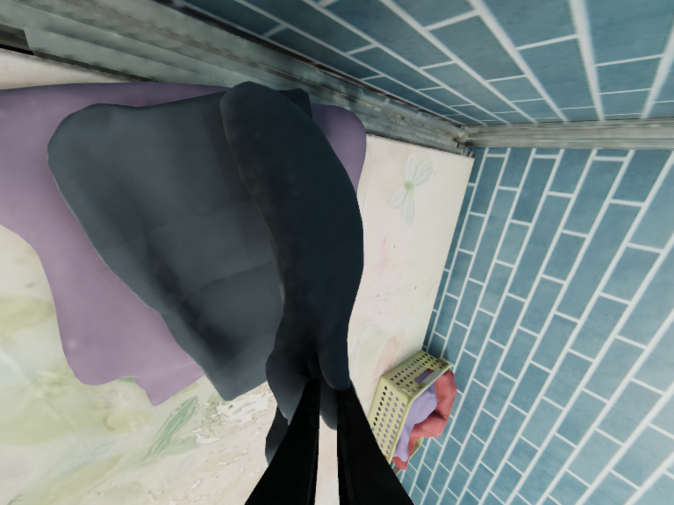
How far from the camera would you say point column 498, row 351 is? [inches]
21.6 in.
From where the camera stands, is point column 12, row 297 or the green plastic basket at column 405, row 398 closer?
Point column 12, row 297.
Given 8 in, is point column 165, row 320 nearer the camera than that?
Yes.
Need to know if point column 290, row 439 is further from the camera than point column 524, row 313.
No.
I need to know if point column 410, row 416 is closer than 11 in to the camera.
No.
Distance of point column 510, row 381 from camera < 9 in?
No.
